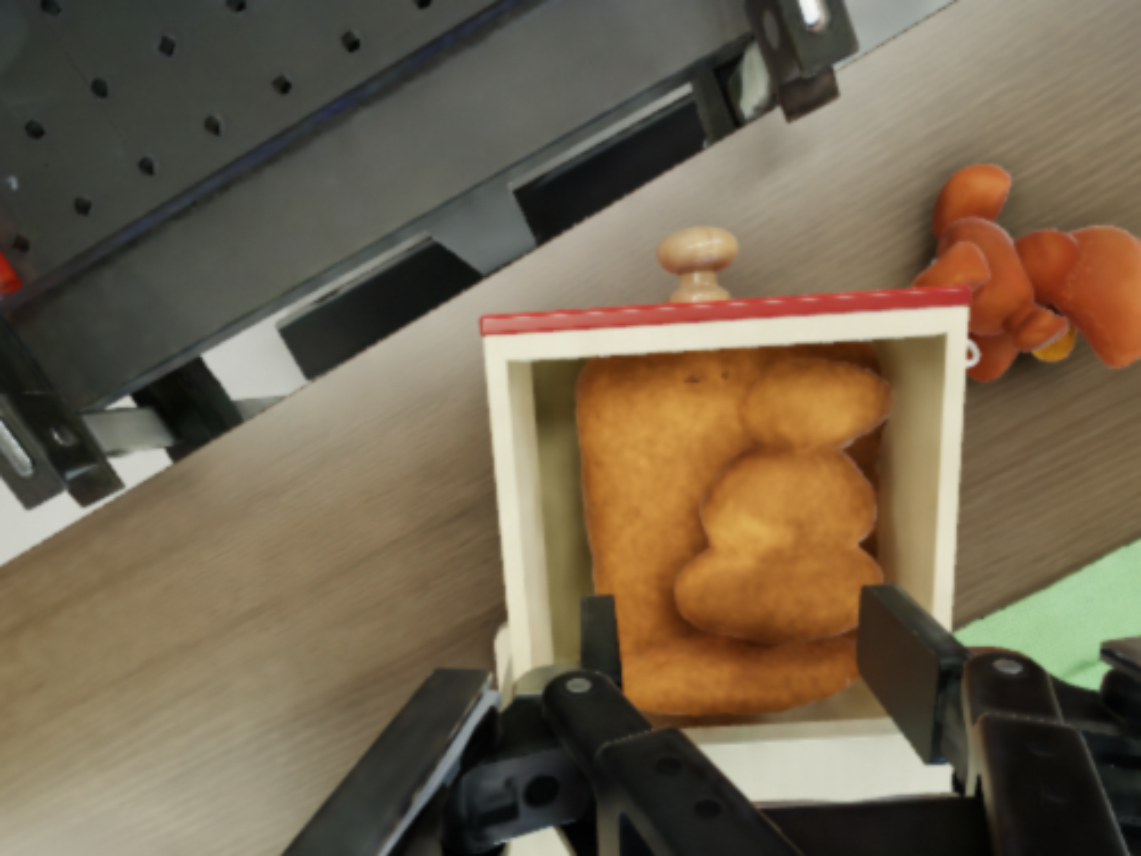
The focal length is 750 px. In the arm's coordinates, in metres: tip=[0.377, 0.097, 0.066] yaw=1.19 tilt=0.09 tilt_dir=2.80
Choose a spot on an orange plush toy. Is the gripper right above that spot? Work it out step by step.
Orange plush toy: at (1121, 310)
Spot straight below the gripper: (704, 569)
Gap right in the picture ≈ 0.133 m
Gap up in the picture ≈ 0.065 m
Picture right, in the arm's axes = (cos(yaw), sin(yaw)) = (cos(1.19), sin(1.19)) = (0.372, 0.928)
Picture up, in the arm's axes = (-sin(yaw), cos(yaw)) = (-0.928, 0.372)
Move = gap right · picture right + gap up · picture up = 0.133 · (0.372, 0.928) + 0.065 · (-0.928, 0.372) = (-0.011, 0.148) m
New position = tip + move = (0.377, 0.097) + (-0.011, 0.148) = (0.366, 0.245) m
Length of the move = √((-0.011)² + 0.148²) = 0.148 m
Lined up (within 0.02 m)? 0.148 ≥ 0.02, so no
